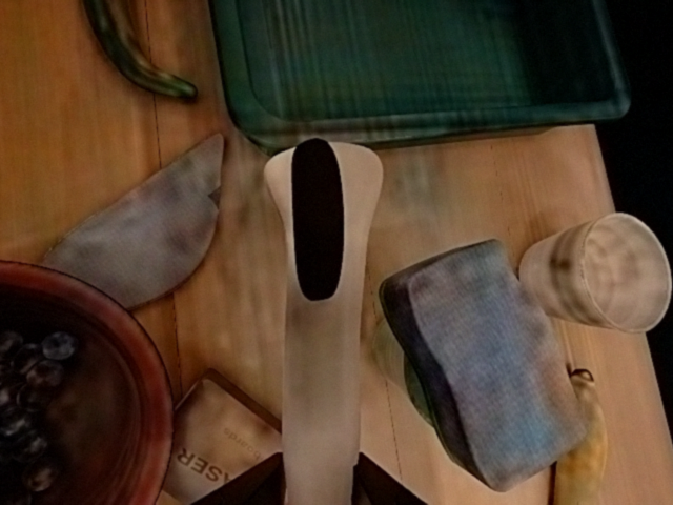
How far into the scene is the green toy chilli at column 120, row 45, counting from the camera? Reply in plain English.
The range from the camera to the green toy chilli at column 120, row 45 is 24.0 cm.
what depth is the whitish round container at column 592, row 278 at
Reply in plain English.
From the viewpoint of this photo, the whitish round container at column 592, row 278 is 33.7 cm away.
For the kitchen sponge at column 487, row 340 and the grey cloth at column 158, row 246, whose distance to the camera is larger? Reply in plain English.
Of the pair the kitchen sponge at column 487, row 340 and the grey cloth at column 158, row 246, the one farther out is the grey cloth.
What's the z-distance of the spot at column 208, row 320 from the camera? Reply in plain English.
In this image, the depth of the spot at column 208, row 320 is roughly 25.1 cm.
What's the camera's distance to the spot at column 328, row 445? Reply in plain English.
The spot at column 328, row 445 lies at roughly 10.5 cm from the camera.
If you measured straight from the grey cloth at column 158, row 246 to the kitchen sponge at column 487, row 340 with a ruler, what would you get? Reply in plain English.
The 3D distance between the grey cloth at column 158, row 246 and the kitchen sponge at column 487, row 340 comes to 21.2 cm.
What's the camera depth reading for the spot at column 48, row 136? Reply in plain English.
In this image, the depth of the spot at column 48, row 136 is roughly 24.1 cm.
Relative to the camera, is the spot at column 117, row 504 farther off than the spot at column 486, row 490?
no
